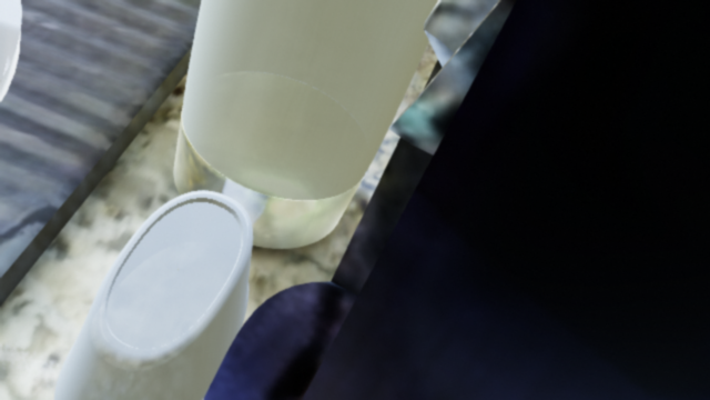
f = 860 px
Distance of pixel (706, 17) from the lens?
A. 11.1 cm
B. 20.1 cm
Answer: A
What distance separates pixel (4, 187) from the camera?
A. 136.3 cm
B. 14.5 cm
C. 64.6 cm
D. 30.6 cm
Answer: D
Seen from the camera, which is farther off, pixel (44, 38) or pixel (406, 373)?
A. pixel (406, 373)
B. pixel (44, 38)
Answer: B
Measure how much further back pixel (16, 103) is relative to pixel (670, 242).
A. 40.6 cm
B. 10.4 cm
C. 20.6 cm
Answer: C
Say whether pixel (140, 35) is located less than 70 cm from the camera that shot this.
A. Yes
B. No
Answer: A
